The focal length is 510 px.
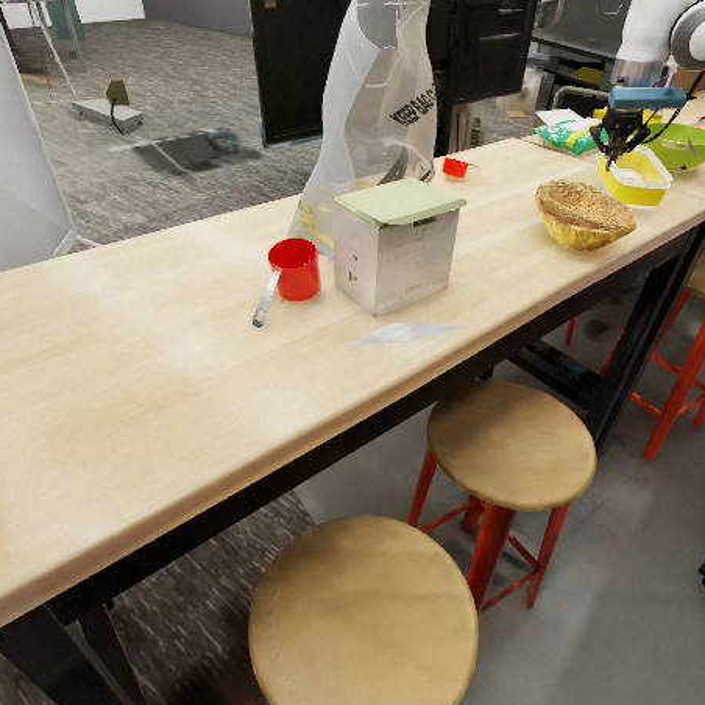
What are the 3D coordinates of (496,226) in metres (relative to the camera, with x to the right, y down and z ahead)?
(0.300, -0.258, 1.054)

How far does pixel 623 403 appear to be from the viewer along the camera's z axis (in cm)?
161.3

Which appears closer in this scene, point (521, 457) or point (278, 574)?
point (278, 574)

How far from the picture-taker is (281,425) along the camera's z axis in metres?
0.614

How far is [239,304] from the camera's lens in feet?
2.665

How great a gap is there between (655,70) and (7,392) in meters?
1.250

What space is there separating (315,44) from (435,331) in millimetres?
1554

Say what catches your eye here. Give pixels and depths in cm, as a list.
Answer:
- wicker basket (560, 230): 94.7 cm
- white box (395, 262): 75.1 cm
- stool (328, 601): 77.0 cm

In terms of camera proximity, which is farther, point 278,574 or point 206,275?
point 206,275

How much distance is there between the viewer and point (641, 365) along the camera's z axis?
151.5cm

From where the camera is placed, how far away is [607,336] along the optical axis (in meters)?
2.390

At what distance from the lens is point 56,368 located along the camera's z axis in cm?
68.7

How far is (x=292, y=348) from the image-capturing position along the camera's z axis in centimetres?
72.9

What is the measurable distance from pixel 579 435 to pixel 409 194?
621 mm

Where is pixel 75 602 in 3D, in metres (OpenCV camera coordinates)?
(-0.285, 0.259, 0.533)

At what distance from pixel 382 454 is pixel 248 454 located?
1.284 meters

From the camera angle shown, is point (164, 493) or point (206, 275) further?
point (206, 275)

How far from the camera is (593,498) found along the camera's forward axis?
1682 mm
